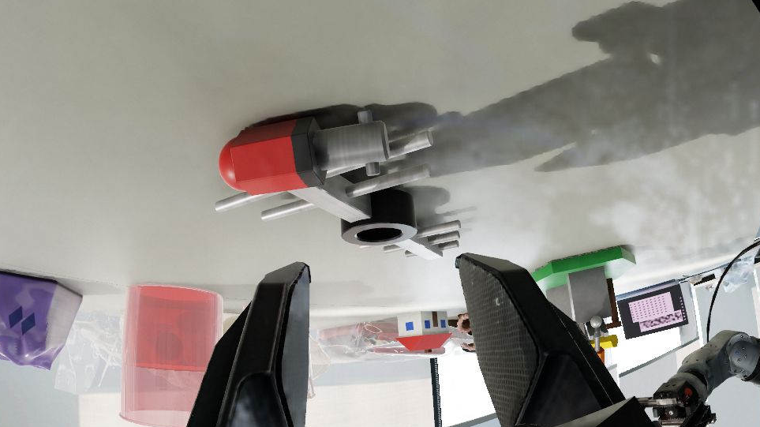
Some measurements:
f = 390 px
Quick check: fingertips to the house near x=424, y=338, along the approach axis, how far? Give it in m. 0.30 m
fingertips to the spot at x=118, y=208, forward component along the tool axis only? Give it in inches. 1 in
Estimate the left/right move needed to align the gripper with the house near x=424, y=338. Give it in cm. 9 cm to the right
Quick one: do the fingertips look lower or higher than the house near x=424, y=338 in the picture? higher
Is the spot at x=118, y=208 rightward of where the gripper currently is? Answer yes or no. no
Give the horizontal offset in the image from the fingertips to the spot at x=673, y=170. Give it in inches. 5 in to the right
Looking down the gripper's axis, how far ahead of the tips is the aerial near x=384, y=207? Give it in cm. 2 cm
